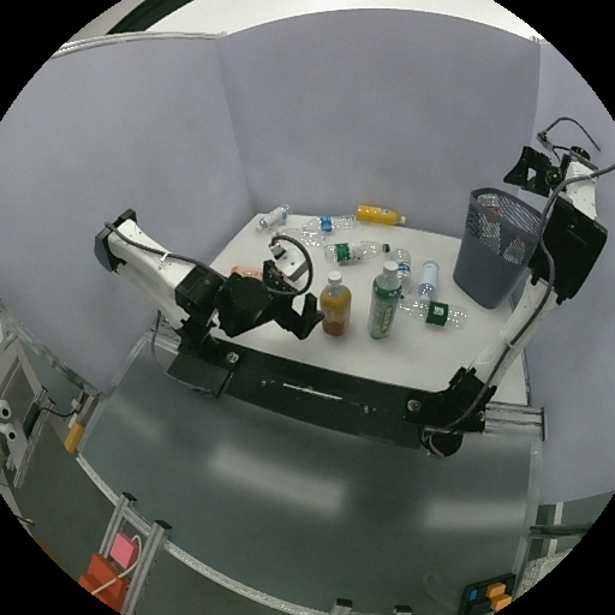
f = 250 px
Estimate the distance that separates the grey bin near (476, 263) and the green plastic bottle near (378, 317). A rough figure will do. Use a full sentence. Going straight from the grey bin near (476, 263) to the green plastic bottle near (378, 317) covers 36 centimeters.
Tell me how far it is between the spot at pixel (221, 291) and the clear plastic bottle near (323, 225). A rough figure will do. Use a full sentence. From the spot at pixel (221, 291) to the clear plastic bottle near (323, 225) it is 70 centimeters.
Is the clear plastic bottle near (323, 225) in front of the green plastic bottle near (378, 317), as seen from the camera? nope
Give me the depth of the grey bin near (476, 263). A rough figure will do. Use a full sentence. From the look of it, the grey bin near (476, 263) is 59 centimeters from the camera.
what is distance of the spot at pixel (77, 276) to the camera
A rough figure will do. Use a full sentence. In camera coordinates, the spot at pixel (77, 276) has a depth of 44 centimeters.
